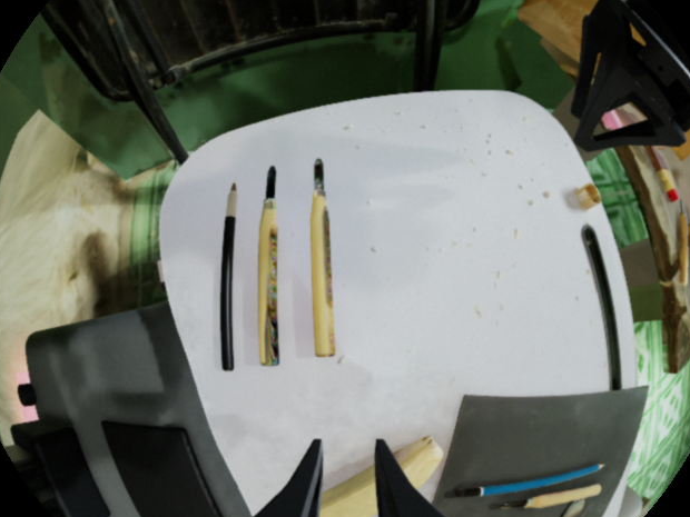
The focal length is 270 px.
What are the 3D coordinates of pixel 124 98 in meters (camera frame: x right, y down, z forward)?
(-0.367, -0.264, 0.287)

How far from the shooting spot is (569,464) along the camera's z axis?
0.129 meters

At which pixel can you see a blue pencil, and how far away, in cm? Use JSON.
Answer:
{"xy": [513, 488], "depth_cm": 12.5}

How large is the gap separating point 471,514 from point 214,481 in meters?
0.245

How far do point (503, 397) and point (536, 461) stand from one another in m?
0.080

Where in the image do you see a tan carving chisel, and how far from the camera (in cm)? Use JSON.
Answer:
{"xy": [267, 294], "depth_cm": 16.1}

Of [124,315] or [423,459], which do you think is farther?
[124,315]

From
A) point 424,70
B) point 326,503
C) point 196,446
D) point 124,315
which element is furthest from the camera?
point 424,70

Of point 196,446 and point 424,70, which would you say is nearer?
point 196,446

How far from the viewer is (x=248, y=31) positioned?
276mm

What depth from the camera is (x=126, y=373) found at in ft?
0.706

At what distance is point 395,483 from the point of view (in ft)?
0.213

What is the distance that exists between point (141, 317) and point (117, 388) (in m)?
0.098

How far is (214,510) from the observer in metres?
0.175

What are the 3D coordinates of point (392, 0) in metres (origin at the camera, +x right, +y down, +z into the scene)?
(0.066, -0.370, 0.260)

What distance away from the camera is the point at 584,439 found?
13.3 cm

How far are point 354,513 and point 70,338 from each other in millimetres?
401

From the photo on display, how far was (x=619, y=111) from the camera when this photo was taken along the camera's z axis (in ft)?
0.565

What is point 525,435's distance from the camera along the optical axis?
142mm
